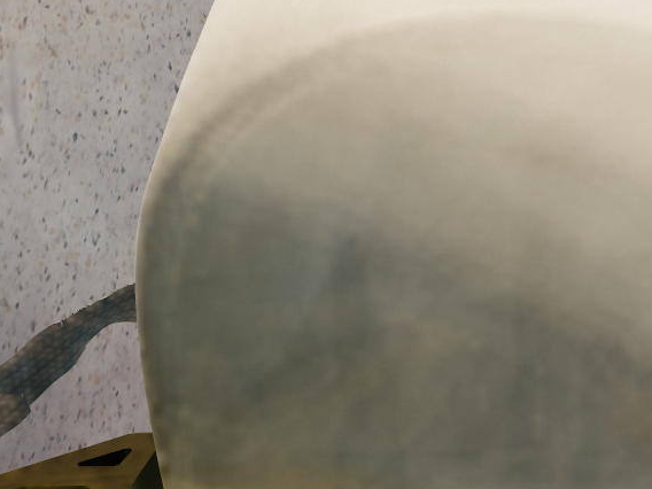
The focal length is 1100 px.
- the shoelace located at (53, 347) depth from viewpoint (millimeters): 209
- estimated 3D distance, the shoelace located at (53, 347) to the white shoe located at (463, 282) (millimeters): 123
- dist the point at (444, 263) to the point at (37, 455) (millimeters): 346
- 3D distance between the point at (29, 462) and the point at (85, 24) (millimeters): 164
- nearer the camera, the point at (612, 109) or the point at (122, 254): point at (612, 109)
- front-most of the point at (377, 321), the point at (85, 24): point at (377, 321)
